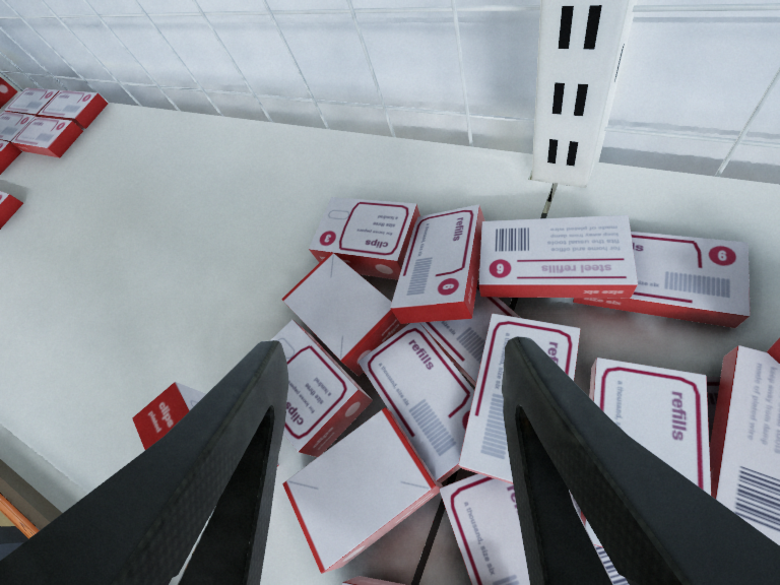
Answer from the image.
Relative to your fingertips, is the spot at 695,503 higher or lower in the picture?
lower
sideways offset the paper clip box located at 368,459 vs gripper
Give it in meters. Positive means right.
-0.010
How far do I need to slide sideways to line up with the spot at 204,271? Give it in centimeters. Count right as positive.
-12.6
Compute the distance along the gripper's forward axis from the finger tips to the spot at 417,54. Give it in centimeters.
26.7
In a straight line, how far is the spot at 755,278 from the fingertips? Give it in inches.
7.3
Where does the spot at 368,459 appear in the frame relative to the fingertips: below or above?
below
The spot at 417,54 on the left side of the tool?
no
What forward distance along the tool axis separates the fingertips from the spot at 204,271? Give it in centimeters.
15.2
